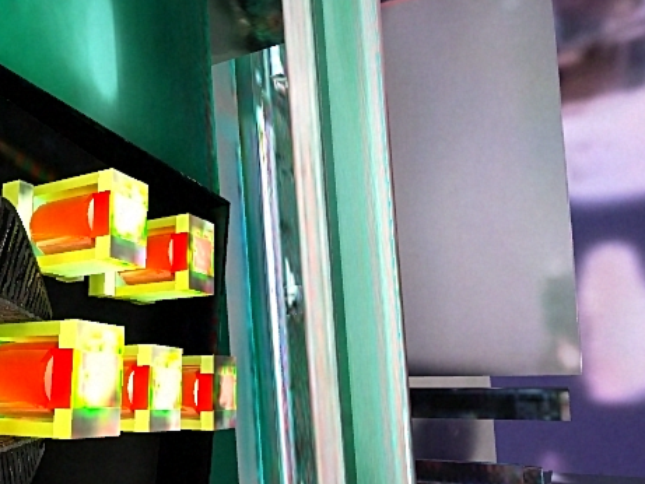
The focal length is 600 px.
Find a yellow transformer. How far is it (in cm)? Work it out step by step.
Position in the image: (21, 374)
Edge pixels: (24, 436), (28, 321)
Size in pixels = sqrt((28 - 24)^2 + (436 - 321)^2) = 115 px
Real size: about 3.2 cm
Depth = focal length * real size / size in pixels = 600 * 3.2 / 115 = 16.7 cm
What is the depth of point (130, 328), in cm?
29.3
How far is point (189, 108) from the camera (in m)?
0.361
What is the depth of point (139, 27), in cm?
32.3
